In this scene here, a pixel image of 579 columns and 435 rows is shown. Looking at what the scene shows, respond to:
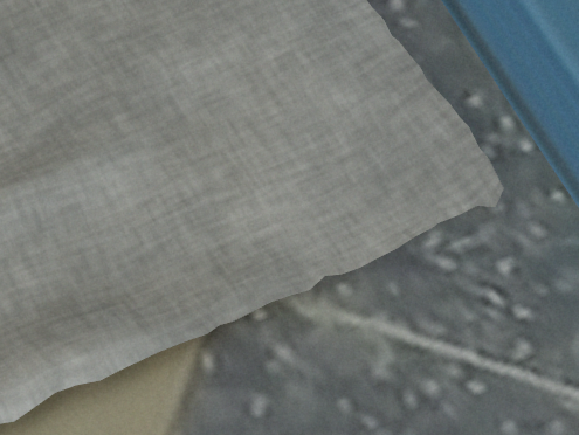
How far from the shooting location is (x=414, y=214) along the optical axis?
367 mm

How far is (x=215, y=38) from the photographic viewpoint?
38.1 cm

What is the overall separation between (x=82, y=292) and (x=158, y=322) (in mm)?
18

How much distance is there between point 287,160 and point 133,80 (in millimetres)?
37

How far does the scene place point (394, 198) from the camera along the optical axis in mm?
368

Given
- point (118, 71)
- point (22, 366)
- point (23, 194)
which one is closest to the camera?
point (22, 366)

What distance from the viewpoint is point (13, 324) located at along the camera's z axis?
1.114 ft

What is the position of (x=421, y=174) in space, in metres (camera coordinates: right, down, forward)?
(0.028, -0.009, 0.372)

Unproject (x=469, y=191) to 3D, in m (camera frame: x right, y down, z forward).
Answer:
(0.038, -0.006, 0.371)

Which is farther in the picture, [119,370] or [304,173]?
[304,173]

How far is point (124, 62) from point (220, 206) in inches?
1.57

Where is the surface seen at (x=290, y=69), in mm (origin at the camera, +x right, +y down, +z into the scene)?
(0, -32, 380)

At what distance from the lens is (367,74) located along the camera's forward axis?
1.253ft

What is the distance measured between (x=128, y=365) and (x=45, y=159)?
50 mm

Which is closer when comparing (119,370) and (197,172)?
(119,370)

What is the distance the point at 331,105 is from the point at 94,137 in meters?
0.052

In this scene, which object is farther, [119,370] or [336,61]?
[336,61]

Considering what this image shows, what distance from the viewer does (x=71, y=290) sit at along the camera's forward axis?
346 mm

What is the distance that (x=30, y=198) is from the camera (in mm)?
351

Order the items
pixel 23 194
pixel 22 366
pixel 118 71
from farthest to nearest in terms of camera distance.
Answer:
pixel 118 71 > pixel 23 194 > pixel 22 366

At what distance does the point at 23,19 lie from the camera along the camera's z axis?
1.231 ft

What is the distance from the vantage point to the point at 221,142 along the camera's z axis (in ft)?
1.210

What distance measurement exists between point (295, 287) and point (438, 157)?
0.046 meters
